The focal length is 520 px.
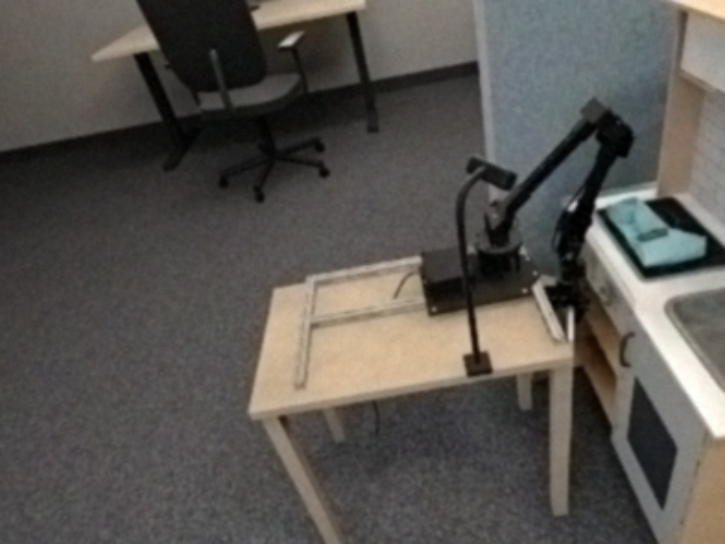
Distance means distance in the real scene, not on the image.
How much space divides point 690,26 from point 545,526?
1080 mm

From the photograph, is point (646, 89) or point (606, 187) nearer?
point (646, 89)

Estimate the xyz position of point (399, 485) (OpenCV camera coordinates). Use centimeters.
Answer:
(10.1, 53.8, 132.5)

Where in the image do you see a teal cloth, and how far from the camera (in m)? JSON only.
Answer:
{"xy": [653, 238], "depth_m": 1.002}

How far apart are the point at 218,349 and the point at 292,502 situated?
2.323ft

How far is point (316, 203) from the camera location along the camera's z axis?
8.650 feet

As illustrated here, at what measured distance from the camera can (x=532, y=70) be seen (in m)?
1.182

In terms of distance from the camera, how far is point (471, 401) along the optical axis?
147.5cm

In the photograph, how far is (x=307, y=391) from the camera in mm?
927

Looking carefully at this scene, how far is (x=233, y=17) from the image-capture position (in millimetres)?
2261

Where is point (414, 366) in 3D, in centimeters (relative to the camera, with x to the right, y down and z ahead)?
(9.6, 16.4, 91.6)

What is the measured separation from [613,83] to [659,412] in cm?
77.4

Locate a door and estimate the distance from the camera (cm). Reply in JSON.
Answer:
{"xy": [650, 436], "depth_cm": 92.3}

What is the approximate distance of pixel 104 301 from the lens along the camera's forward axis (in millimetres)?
2330

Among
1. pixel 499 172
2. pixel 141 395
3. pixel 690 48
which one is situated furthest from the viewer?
pixel 141 395

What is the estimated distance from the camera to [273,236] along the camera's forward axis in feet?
8.077

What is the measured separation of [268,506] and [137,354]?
889mm

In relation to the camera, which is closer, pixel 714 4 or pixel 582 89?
pixel 714 4

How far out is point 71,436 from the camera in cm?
173.8
